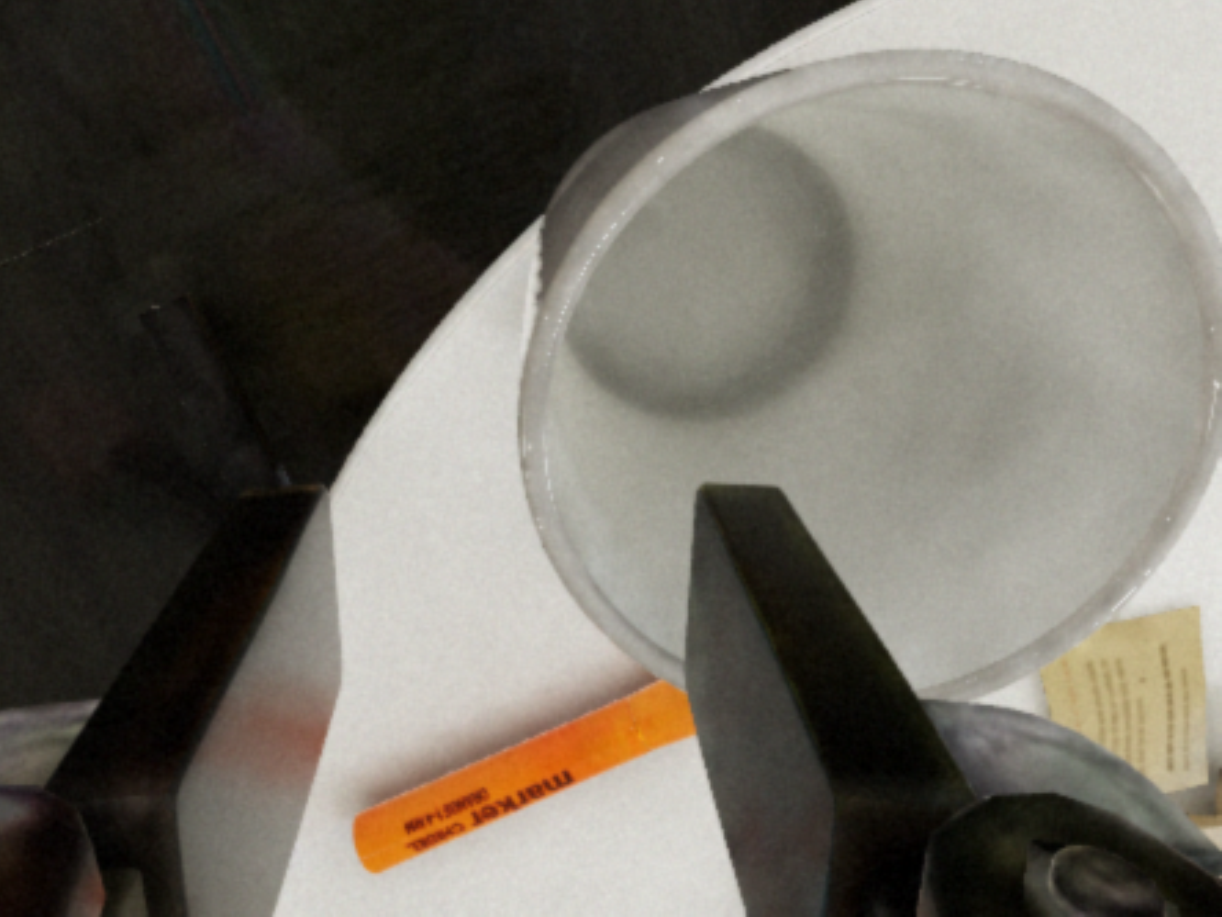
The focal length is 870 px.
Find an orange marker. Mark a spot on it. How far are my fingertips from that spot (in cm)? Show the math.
Where the fingertips would meet: at (512, 576), depth: about 8.1 cm
Orange marker: at (606, 747), depth: about 25.3 cm
Forward = object depth - fingertip depth = 25.3 - 8.1 = 17.2 cm
Right of the fingertips: about 2.6 cm
Down from the fingertips: about 8.7 cm
Total distance = sqrt(forward^2 + right^2 + down^2) = sqrt(17.2^2 + 2.6^2 + 8.7^2) = 19.4 cm
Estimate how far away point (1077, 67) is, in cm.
21.3
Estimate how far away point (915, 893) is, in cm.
4.1
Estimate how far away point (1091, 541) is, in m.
0.12
